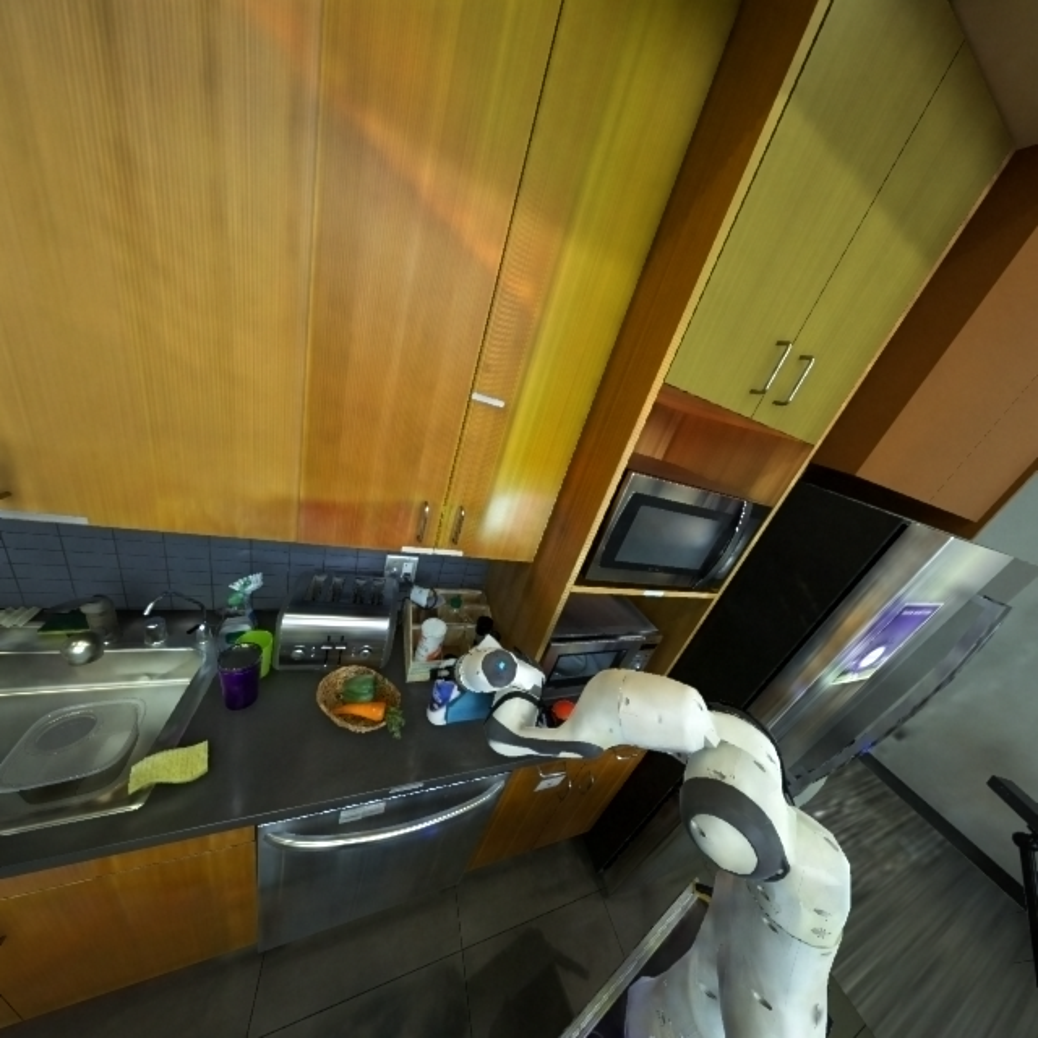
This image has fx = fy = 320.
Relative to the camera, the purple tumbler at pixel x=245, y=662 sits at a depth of 83.6 centimeters.
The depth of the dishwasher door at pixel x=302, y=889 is 85.1 centimeters.
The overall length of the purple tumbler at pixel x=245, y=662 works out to 16.9 centimeters.
